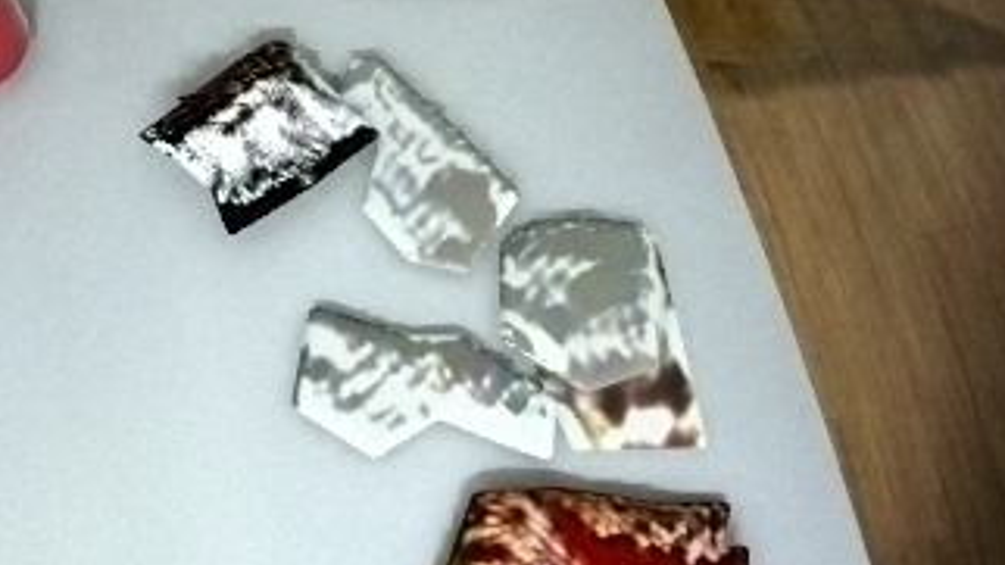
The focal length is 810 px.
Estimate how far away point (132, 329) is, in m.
0.363
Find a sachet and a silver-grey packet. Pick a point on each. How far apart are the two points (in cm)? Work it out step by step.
Sachet: at (338, 376), depth ~ 36.7 cm
Silver-grey packet: at (553, 313), depth ~ 39.9 cm
Difference in the image plane ~ 10.6 cm
Depth difference = 39.9 - 36.7 = 3.2 cm
Distance = sqrt(difference in the image plane**2 + depth difference**2) = sqrt(10.6**2 + 3.2**2) = 11.1 cm
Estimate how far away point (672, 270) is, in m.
0.432
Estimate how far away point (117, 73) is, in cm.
43.3
